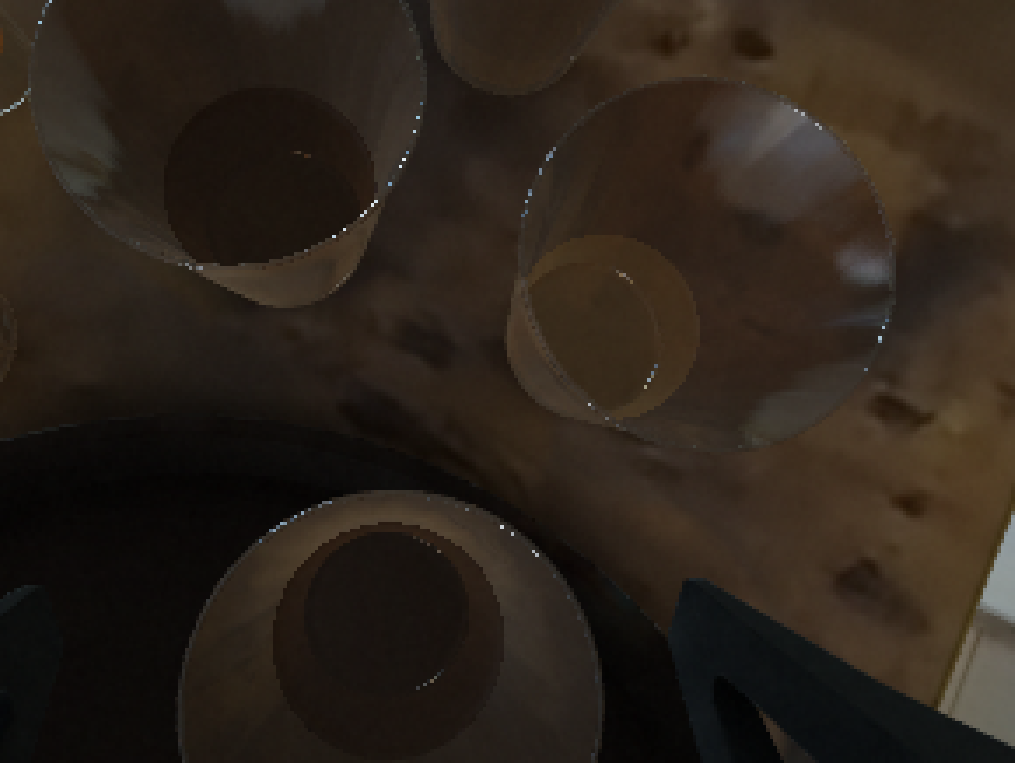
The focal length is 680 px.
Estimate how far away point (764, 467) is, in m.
0.22
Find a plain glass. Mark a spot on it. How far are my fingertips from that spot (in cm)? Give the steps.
Where the fingertips would meet: pixel (371, 617), depth ≈ 10.9 cm
Plain glass: pixel (390, 638), depth ≈ 17.1 cm
Forward = object depth - fingertip depth = 17.1 - 10.9 = 6.2 cm
Right of the fingertips ≈ 0.1 cm
Down from the fingertips ≈ 2.5 cm
Straight-line distance = √(forward² + right² + down²) = √(6.2² + 0.1² + 2.5²) = 6.7 cm
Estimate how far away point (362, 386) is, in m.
0.21
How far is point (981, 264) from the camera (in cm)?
22.9
